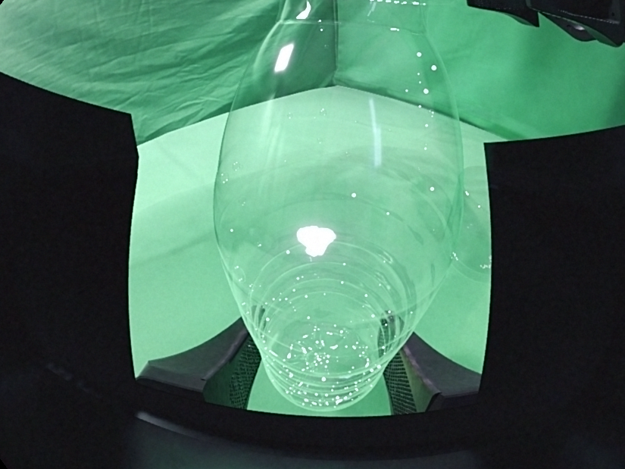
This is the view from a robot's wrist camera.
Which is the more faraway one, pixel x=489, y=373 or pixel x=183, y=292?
Pixel x=183, y=292.
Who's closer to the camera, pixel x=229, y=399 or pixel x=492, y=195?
Pixel x=492, y=195.
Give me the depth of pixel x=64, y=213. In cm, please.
2.2 cm.
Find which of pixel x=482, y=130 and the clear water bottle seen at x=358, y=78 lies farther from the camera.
Pixel x=482, y=130.
